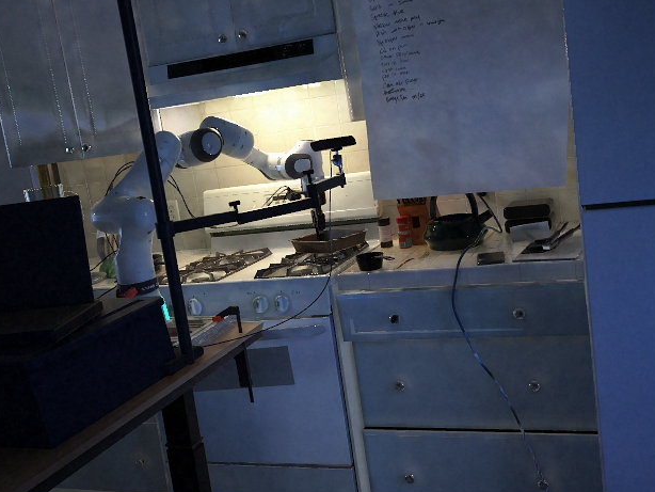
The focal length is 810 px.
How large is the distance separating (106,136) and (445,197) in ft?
4.359

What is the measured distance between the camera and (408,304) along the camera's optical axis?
2437 millimetres

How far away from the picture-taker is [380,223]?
286.6 centimetres

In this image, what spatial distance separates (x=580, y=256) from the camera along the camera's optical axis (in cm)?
232.7

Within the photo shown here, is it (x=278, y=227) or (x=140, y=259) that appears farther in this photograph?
(x=278, y=227)

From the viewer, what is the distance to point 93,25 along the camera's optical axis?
3056 millimetres

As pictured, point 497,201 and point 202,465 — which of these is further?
point 497,201

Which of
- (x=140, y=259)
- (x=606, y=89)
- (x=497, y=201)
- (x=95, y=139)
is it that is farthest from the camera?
(x=95, y=139)

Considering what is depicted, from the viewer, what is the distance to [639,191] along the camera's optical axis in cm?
196.6

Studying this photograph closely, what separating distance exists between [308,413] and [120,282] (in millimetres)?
749

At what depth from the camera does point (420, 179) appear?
267.4cm

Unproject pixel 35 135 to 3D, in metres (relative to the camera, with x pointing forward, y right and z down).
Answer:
(3.270, -1.176, -0.447)

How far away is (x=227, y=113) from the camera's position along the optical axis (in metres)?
3.273

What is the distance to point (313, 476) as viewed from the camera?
8.729ft

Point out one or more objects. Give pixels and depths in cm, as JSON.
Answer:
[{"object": "dark kettle", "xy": [456, 238], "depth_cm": 261.6}, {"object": "small black container", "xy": [369, 257], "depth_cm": 261.5}, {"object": "flat board", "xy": [566, 251], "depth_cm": 238.9}, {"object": "burner grate", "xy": [213, 259], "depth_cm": 308.4}]

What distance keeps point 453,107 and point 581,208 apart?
25.43 inches

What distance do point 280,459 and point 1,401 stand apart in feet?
3.991

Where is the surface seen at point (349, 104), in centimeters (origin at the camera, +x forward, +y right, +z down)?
(274.3, 7.4, -48.0)
